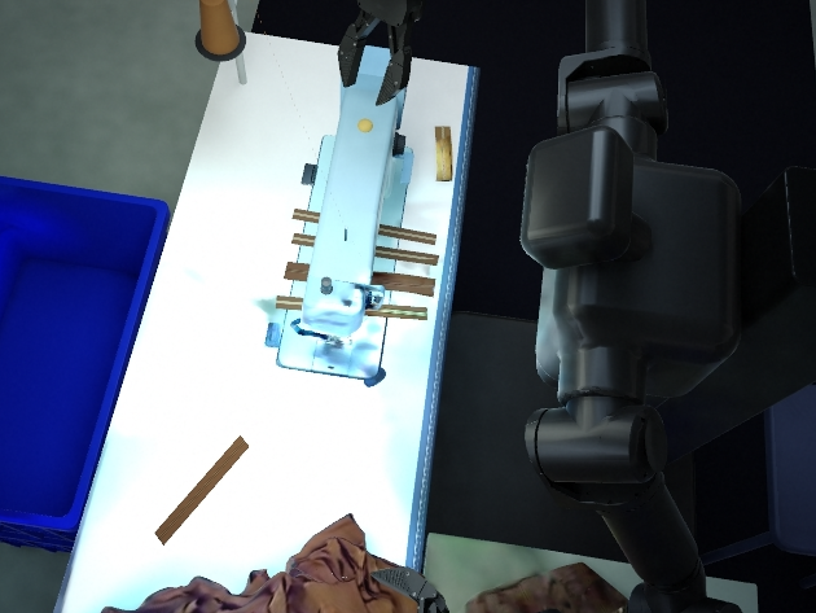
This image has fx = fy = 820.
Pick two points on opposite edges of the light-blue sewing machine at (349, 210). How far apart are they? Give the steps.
Actual span ≈ 17.9 cm
Opposite edges: (308, 203), (402, 219)
Span in the image = sqrt((402 - 308)^2 + (219 - 203)^2) = 95 px
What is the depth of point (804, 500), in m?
1.659
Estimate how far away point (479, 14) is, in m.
2.711
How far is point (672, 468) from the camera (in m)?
1.819
